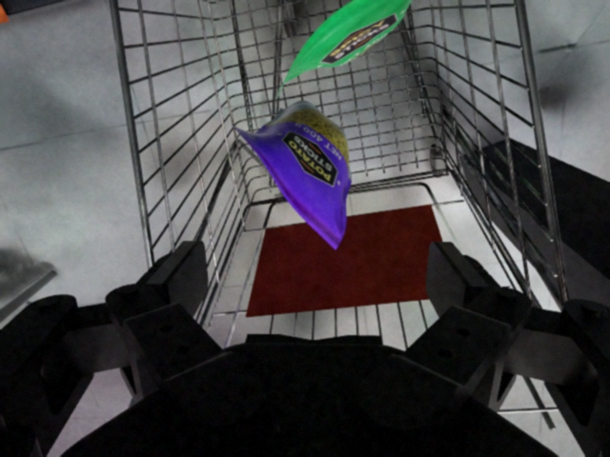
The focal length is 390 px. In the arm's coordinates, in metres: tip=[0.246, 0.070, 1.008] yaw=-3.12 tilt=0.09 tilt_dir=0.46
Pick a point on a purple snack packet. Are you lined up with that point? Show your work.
Purple snack packet: pixel (315, 160)
Where the gripper would land: (347, 95)
Offset right in the picture ≈ -0.036 m
Offset up in the picture ≈ -0.045 m
Picture right, in the arm's axes = (cos(yaw), sin(yaw)) = (cos(-3.12), sin(-3.12)) = (-1.000, -0.022)
Picture up, in the arm's axes = (-sin(yaw), cos(yaw)) = (0.022, -1.000)
Move = offset right × picture right + offset up × picture up = -0.036 × (-1.000, -0.022) + (-0.045) × (0.022, -1.000) = (0.035, 0.046) m
New position = tip + move = (0.246, 0.070) + (0.035, 0.046) = (0.281, 0.116) m
Length of the move = √(0.035² + 0.046²) = 0.058 m
Lined up (within 0.02 m)? 0.058 ≥ 0.02, so no
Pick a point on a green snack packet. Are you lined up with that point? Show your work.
Green snack packet: pixel (362, 19)
Where the gripper would land: (347, 95)
Offset right in the picture ≈ 0.021 m
Offset up in the picture ≈ 0.116 m
Picture right, in the arm's axes = (cos(yaw), sin(yaw)) = (cos(-3.12), sin(-3.12)) = (-1.000, -0.022)
Picture up, in the arm's axes = (-sin(yaw), cos(yaw)) = (0.022, -1.000)
Move = offset right × picture right + offset up × picture up = 0.021 × (-1.000, -0.022) + 0.116 × (0.022, -1.000) = (-0.018, -0.116) m
New position = tip + move = (0.246, 0.070) + (-0.018, -0.116) = (0.228, -0.046) m
Length of the move = √((-0.018)² + (-0.116)²) = 0.117 m
Lined up (within 0.02 m)? 0.117 ≥ 0.02, so no
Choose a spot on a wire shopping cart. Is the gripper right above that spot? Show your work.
Wire shopping cart: pixel (318, 280)
Where the gripper would land: (347, 95)
Offset right in the picture ≈ -0.027 m
Offset up in the picture ≈ -0.204 m
Picture right, in the arm's axes = (cos(yaw), sin(yaw)) = (cos(-3.12), sin(-3.12)) = (-1.000, -0.022)
Picture up, in the arm's axes = (-sin(yaw), cos(yaw)) = (0.022, -1.000)
Move = offset right × picture right + offset up × picture up = -0.027 × (-1.000, -0.022) + (-0.204) × (0.022, -1.000) = (0.023, 0.205) m
New position = tip + move = (0.246, 0.070) + (0.023, 0.205) = (0.269, 0.275) m
Length of the move = √(0.023² + 0.205²) = 0.206 m
Lined up (within 0.02 m)? 0.206 ≥ 0.02, so no
